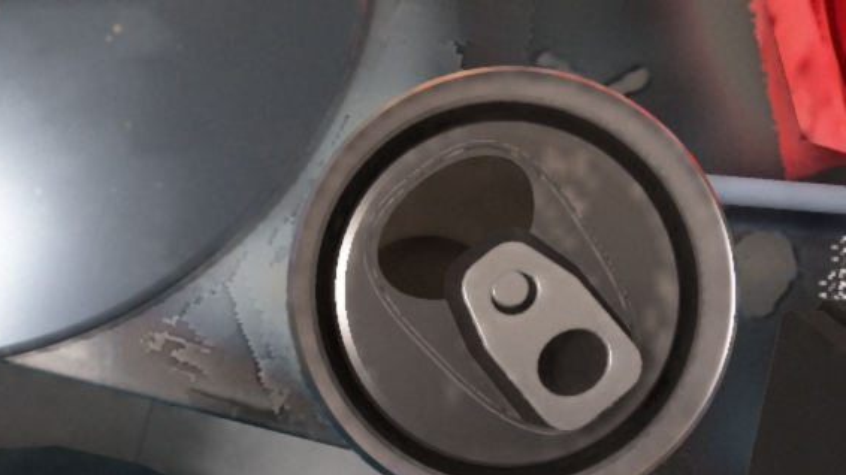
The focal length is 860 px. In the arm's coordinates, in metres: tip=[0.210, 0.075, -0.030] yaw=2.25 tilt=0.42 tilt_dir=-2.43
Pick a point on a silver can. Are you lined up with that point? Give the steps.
Silver can: pixel (519, 335)
Spot straight below the gripper: (352, 396)
Offset right in the picture ≈ 0.019 m
Offset up in the picture ≈ 0.008 m
Picture right, in the arm's axes = (cos(yaw), sin(yaw)) = (cos(2.25), sin(2.25)) = (-0.628, 0.778)
Picture up, in the arm's axes = (-sin(yaw), cos(yaw)) = (-0.778, -0.628)
Move = offset right · picture right + offset up · picture up = 0.019 · (-0.628, 0.778) + 0.008 · (-0.778, -0.628) = (-0.018, 0.010) m
New position = tip + move = (0.210, 0.075) + (-0.018, 0.010) = (0.192, 0.085) m
Length of the move = √((-0.018)² + 0.010²) = 0.021 m
Lined up (within 0.02 m)? 0.021 ≥ 0.02, so no
